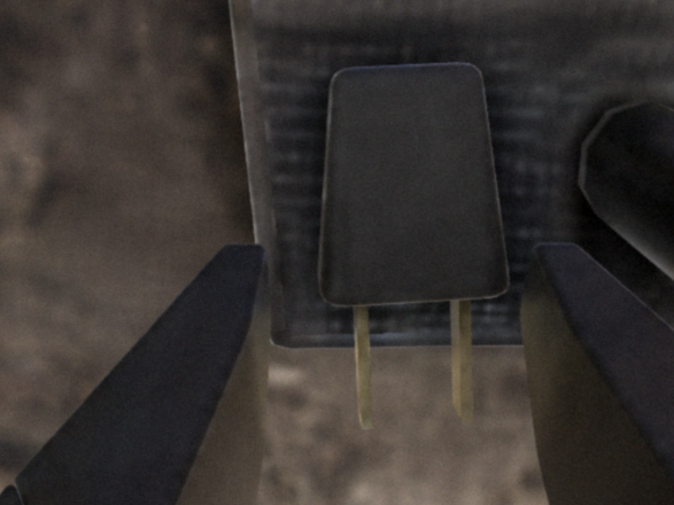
Depth of the spot at 297,259 from the viewer? A rough figure will do. Reply in plain English.

10 centimetres, roughly.

How far off is the spot at 276,122 from whoever took this picture? A rough figure will do. Reply in plain English.

The camera is 10 centimetres from the spot at 276,122.

How far would I have to move to get from the spot at 477,28 to the spot at 297,259 in a straight line? A rough figure will do. Reply in plain English.

It's about 4 centimetres.

Range to the spot at 477,28? A rough figure will do. Reply in plain English.

That's 10 centimetres.

Given the spot at 663,16 and the spot at 545,312, return the one closer to the camera. Reply in plain English.

The closer one is the spot at 545,312.

Let me know the depth of the spot at 285,286. A rough figure will do. Reply in plain English.

Close to 11 centimetres.

Depth estimate for the spot at 442,232, please. A rough figure will do. Reply in plain English.

Maybe 9 centimetres.

